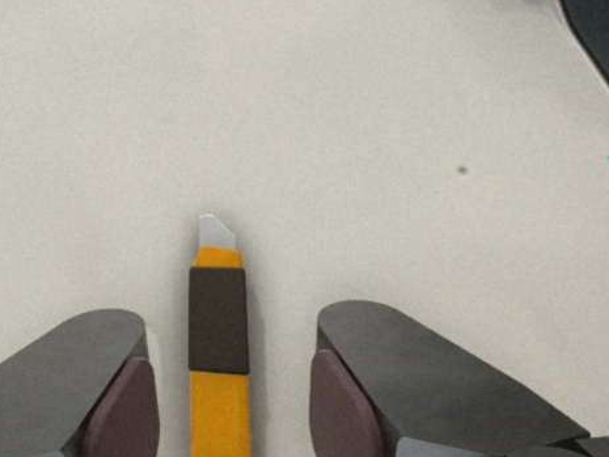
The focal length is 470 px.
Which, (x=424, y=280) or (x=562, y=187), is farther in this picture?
(x=562, y=187)

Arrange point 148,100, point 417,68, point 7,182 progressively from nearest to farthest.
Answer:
point 7,182 < point 148,100 < point 417,68

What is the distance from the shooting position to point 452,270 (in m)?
0.174

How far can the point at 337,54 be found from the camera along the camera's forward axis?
0.204m

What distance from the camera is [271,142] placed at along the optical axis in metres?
0.185

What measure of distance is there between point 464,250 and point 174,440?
4.65 inches

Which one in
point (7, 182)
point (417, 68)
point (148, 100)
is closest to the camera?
point (7, 182)

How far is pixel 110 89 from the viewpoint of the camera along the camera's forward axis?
0.606 ft

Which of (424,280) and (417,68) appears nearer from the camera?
(424,280)

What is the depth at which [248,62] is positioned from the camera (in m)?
0.197

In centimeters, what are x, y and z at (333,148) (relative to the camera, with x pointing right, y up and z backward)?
(1.0, 3.0, -18.7)

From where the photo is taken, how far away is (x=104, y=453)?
0.247 feet

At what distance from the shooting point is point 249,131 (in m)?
0.185

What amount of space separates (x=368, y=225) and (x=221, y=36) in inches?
3.98

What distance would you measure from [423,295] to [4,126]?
6.67 inches

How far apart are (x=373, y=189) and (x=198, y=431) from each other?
10.5cm

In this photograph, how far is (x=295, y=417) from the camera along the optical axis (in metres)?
0.148

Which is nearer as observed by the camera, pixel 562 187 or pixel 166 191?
pixel 166 191

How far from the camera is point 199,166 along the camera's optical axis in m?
0.177

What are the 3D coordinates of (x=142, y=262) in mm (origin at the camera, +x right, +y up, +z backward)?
(-57, -12, -160)

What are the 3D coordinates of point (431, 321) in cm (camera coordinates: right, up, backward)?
(4.2, -3.2, -16.6)

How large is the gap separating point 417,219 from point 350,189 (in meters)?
0.026

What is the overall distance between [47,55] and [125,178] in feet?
0.222
